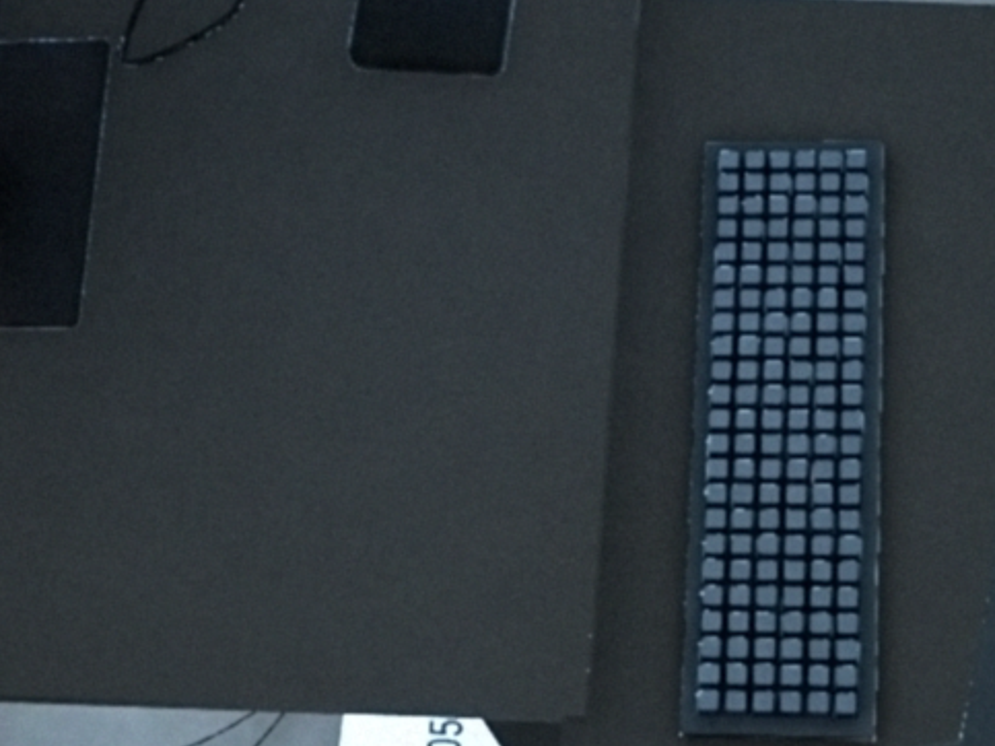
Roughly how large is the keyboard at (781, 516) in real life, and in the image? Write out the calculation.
Actual span: about 45.5 cm
Endpoints: (777, 739), (789, 142)
Span in pixels = sqrt((789 - 777)^2 + (739 - 142)^2) = 597 px
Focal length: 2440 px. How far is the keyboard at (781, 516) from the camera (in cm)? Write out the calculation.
Depth = focal length * actual span / span in pixels = 2440 * 45.5 / 597 = 186.0 cm
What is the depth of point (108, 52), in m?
1.864
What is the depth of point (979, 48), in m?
1.879
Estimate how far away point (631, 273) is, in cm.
184.1
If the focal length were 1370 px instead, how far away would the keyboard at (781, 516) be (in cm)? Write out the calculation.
Depth = focal length * actual span / span in pixels = 1370 * 45.5 / 597 = 104.4 cm
